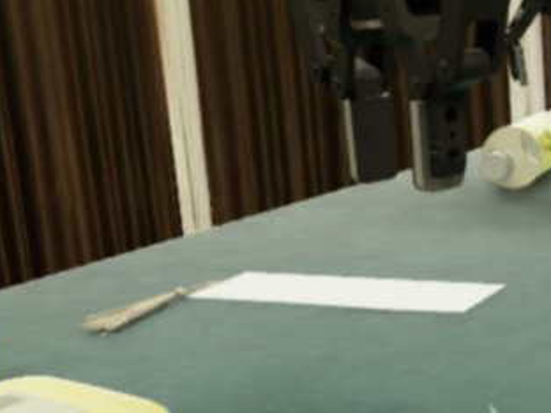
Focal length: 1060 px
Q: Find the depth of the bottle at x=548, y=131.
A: ~106 centimetres
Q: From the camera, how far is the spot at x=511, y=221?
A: ~88 centimetres
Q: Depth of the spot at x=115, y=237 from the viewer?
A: ~156 centimetres
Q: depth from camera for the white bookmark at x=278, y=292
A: ~73 centimetres
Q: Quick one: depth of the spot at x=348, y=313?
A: ~66 centimetres
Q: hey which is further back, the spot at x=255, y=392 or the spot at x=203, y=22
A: the spot at x=203, y=22
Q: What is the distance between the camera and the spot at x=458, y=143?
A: ~43 centimetres
